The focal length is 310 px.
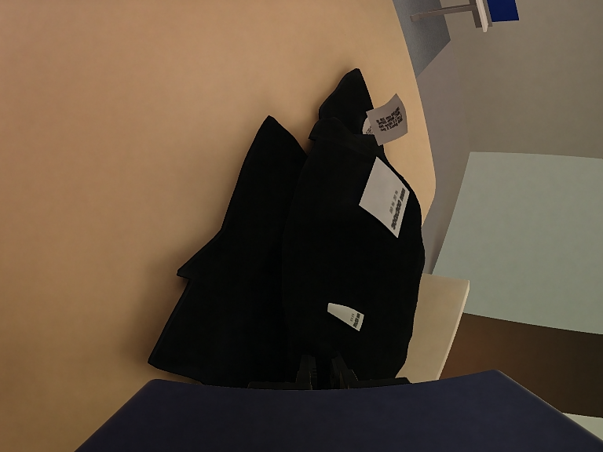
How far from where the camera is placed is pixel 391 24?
1.310 ft

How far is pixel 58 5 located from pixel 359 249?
0.761ft

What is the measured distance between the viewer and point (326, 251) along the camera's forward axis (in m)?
0.187

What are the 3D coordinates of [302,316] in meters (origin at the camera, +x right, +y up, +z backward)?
(0.001, -0.054, -0.177)

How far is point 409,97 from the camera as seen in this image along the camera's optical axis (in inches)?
18.09

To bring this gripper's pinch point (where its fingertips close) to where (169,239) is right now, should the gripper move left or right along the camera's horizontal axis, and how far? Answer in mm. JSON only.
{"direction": "left", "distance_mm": 93}

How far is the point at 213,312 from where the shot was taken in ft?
0.568

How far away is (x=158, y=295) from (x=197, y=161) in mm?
88

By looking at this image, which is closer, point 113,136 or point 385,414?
point 385,414

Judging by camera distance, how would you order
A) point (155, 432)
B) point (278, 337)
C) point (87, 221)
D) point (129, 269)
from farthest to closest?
1. point (278, 337)
2. point (129, 269)
3. point (87, 221)
4. point (155, 432)

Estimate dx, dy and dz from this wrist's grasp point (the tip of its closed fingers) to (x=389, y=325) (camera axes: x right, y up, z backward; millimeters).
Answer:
(59, 4, -58)

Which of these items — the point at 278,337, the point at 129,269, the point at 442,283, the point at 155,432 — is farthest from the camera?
the point at 442,283

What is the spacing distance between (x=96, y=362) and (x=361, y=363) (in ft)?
0.607

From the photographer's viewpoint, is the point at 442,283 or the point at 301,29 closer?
the point at 301,29

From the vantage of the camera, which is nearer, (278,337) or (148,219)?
(148,219)

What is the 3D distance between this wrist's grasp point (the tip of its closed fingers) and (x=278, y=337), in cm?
6.5

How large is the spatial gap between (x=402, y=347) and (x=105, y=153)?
26.6 centimetres

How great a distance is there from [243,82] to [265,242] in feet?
0.389

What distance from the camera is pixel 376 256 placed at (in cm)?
19.1

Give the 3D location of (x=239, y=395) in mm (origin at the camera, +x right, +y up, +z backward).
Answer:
(-22, -59, -94)

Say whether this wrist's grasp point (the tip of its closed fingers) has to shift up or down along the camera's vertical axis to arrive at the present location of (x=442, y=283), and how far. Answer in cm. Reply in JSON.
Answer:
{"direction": "down", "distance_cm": 3.0}

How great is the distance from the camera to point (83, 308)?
135mm

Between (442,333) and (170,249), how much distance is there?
477 millimetres

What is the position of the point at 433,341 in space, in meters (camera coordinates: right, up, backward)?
(0.229, -0.201, -0.473)

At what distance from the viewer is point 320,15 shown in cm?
26.6

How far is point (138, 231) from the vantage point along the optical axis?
160 mm

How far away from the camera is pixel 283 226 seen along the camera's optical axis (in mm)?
218
